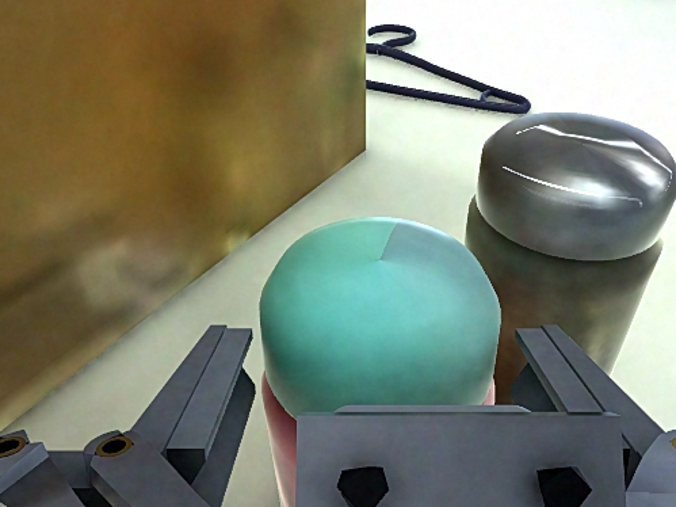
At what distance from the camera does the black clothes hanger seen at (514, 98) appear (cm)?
58.4 centimetres.

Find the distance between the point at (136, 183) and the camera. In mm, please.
319 millimetres.

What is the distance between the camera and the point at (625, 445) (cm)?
11.4 centimetres.

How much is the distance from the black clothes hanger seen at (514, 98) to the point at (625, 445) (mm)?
525 millimetres.

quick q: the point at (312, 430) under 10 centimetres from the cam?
Yep.

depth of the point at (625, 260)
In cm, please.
20.0 centimetres.

